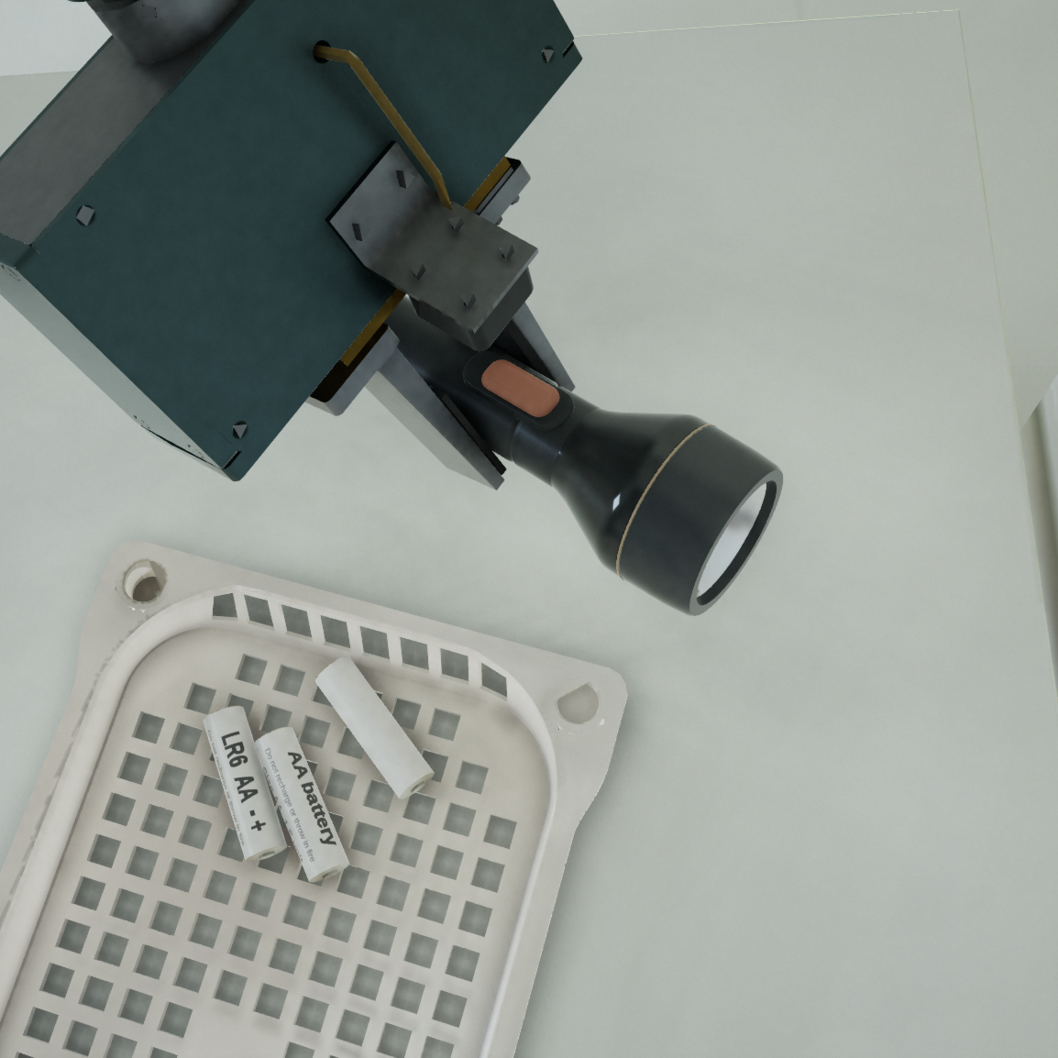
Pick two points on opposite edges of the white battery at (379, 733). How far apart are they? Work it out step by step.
True size ≈ 5.1 cm
Edge pixels: (329, 664), (419, 789)
Size in the image = sqrt((419 - 329)^2 + (789 - 664)^2) = 154 px
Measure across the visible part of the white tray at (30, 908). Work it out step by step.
True size ≈ 16.9 cm
Edge pixels: (30, 797), (545, 937)
Size in the image = sqrt((545 - 30)^2 + (937 - 797)^2) = 534 px
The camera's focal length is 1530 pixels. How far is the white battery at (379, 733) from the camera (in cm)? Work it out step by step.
Depth = focal length * true size / size in the image = 1530 * 5.1 / 154 = 50.7 cm
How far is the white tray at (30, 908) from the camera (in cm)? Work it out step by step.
Depth = focal length * true size / size in the image = 1530 * 16.9 / 534 = 48.4 cm
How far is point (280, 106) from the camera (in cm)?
35.6
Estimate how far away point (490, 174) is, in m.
0.41
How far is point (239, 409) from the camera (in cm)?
37.4
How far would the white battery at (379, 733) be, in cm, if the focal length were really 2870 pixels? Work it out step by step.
Depth = focal length * true size / size in the image = 2870 * 5.1 / 154 = 95.0 cm
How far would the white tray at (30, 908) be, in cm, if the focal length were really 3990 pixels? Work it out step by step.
Depth = focal length * true size / size in the image = 3990 * 16.9 / 534 = 126.3 cm
